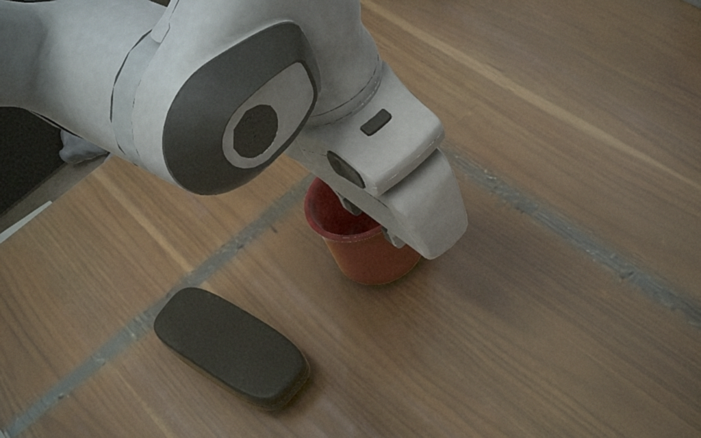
Query: Is point (40, 107) less than 30 cm from the camera? Yes or no?
Result: No
Query: Please report the distance between the lens and the black glasses case at (274, 363). In centimetres, please. Number only.
Result: 77.3
Query: Tell me the distance between the camera and point (18, 325). In centimetres, please. Number only.
Result: 92.7
Query: Distance between the black glasses case at (274, 363) and point (24, 411) please
In centimetres, please. Number only.
Result: 25.4
Query: How far does point (24, 411) lie from the point of view of this shot in centimetres? Number only.
Result: 86.1
Query: what depth is point (577, 28) at
In centimetres, please. Number only.
Result: 94.4
